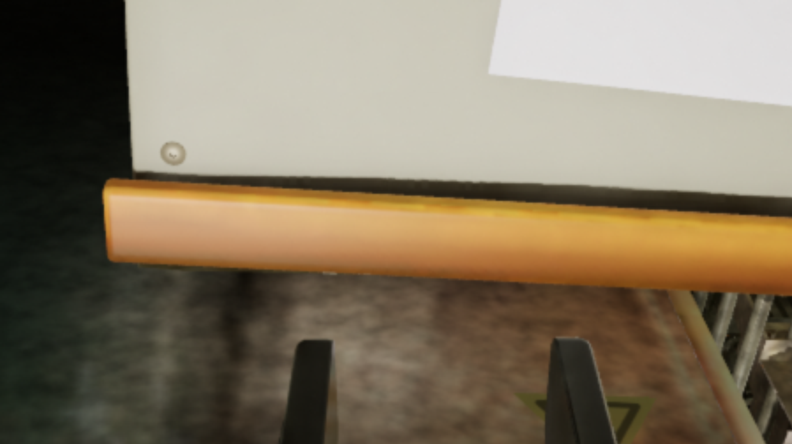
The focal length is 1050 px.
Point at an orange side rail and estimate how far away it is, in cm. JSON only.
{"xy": [164, 224], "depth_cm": 37.9}
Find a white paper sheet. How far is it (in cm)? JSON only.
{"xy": [669, 29], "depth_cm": 36.6}
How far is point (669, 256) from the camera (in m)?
0.398
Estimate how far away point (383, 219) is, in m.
0.383
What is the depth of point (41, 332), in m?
0.459
